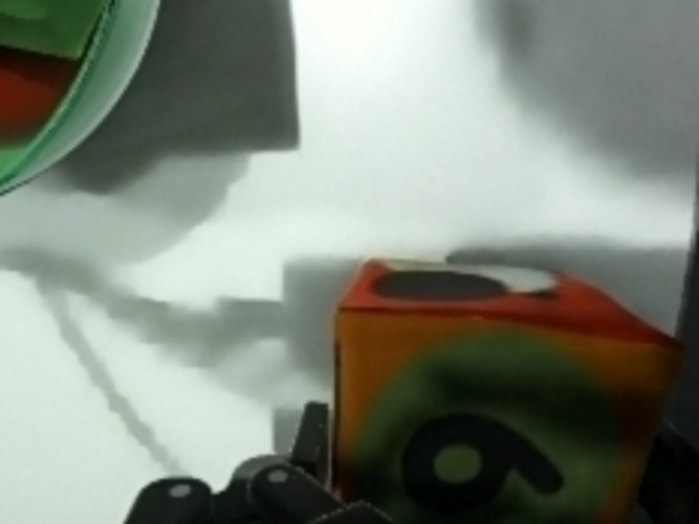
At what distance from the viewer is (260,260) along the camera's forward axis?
0.202 m

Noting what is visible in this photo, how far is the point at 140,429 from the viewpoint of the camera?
0.215 metres

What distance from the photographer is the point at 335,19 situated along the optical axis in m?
0.188

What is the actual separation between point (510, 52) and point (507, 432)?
121 millimetres

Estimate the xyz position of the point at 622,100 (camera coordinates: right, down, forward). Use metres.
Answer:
(0.088, -0.048, 0.187)

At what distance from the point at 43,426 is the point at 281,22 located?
0.174 metres

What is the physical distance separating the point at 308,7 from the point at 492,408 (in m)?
0.134

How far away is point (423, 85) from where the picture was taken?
0.190 m

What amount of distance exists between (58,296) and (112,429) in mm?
55

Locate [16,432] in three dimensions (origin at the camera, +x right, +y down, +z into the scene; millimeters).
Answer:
(-134, 71, 219)

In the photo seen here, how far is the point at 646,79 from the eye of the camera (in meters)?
0.185

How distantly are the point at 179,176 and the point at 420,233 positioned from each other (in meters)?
0.084

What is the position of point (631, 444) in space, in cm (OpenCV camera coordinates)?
(6.7, 4.4, 12.2)

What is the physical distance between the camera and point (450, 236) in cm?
19.7

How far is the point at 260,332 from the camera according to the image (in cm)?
20.6

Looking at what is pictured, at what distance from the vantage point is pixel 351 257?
20.0 centimetres

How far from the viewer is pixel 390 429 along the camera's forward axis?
126mm
